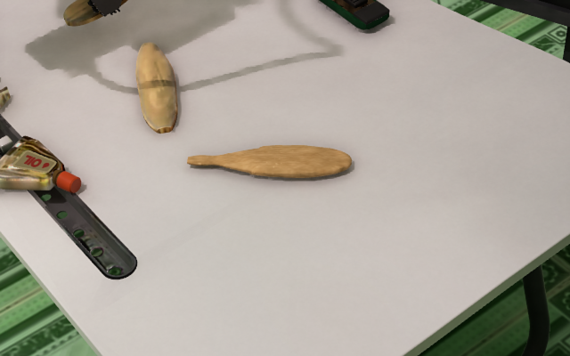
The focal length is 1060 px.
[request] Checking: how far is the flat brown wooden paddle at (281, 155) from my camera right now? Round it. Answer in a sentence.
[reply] The photo places the flat brown wooden paddle at (281, 155) at a depth of 69 cm.
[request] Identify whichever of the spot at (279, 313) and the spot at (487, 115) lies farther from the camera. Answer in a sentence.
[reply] When the spot at (279, 313) and the spot at (487, 115) are compared by camera distance, the farther is the spot at (487, 115).
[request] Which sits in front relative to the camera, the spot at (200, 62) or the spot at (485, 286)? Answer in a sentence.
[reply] Of the spot at (485, 286) and the spot at (200, 62), the one nearer the lens is the spot at (485, 286).
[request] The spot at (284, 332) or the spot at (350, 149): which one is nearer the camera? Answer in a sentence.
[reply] In the depth comparison of the spot at (284, 332) and the spot at (350, 149), the closer one is the spot at (284, 332).
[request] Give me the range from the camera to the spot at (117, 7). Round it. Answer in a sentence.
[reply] The distance from the camera to the spot at (117, 7) is 79 cm.
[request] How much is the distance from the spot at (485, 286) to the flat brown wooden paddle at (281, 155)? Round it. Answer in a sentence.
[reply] distance from the spot at (485, 286) to the flat brown wooden paddle at (281, 155) is roughly 16 cm
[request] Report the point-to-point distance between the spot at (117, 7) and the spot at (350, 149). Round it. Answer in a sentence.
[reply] The spot at (350, 149) lies at a distance from the spot at (117, 7) of about 21 cm.
